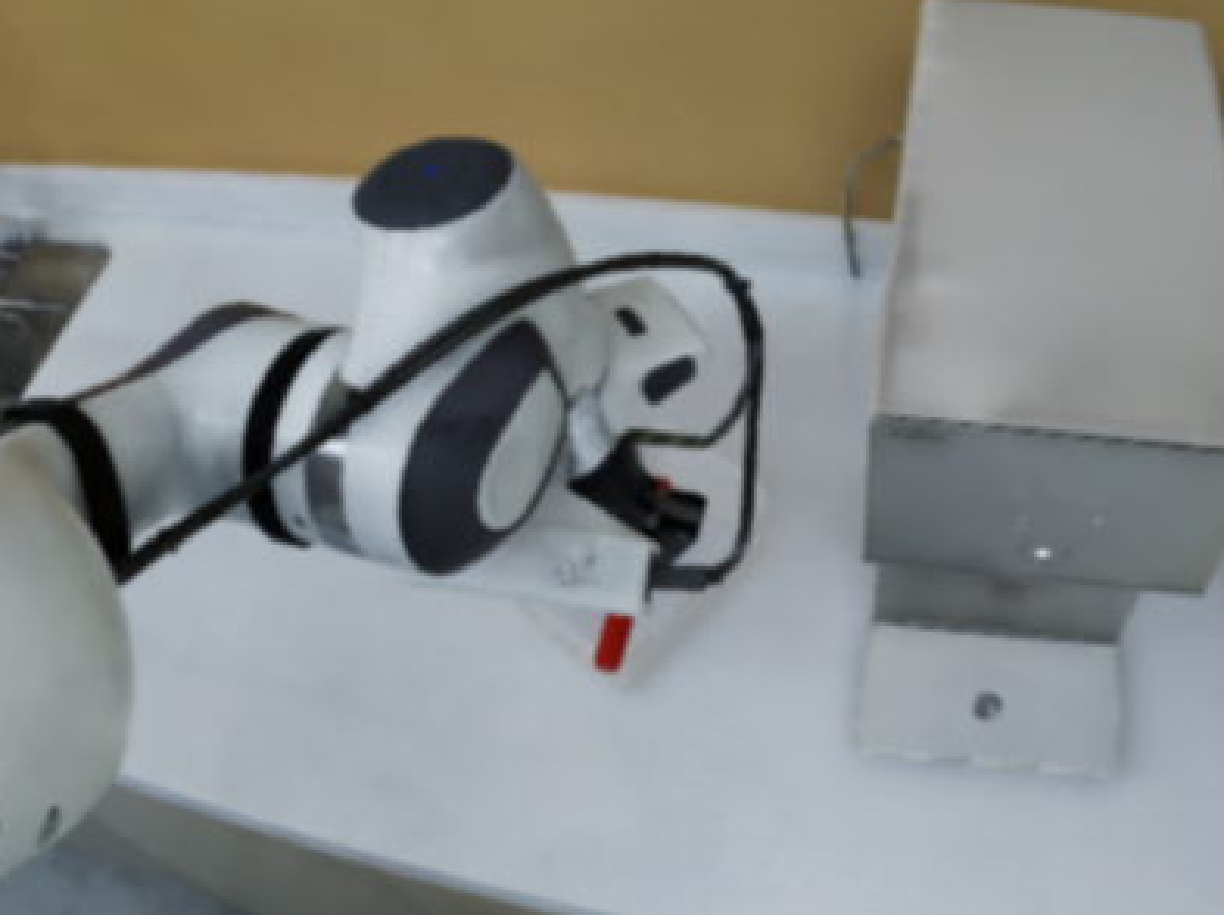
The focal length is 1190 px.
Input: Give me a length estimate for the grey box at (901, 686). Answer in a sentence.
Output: At its longest, the grey box at (901, 686) measures roughly 184 millimeters.
